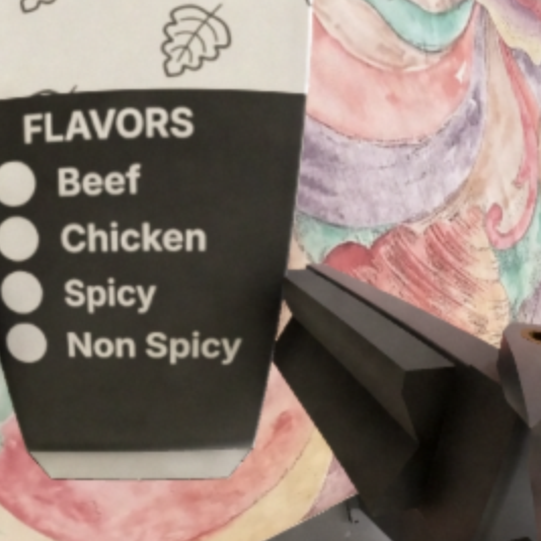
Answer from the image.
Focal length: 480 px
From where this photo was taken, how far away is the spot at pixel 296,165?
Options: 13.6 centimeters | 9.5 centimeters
9.5 centimeters

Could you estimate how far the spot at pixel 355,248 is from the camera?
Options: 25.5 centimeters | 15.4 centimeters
25.5 centimeters

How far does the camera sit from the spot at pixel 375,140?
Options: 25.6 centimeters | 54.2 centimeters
25.6 centimeters

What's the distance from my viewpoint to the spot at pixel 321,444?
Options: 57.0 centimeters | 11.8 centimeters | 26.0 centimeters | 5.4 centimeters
26.0 centimeters

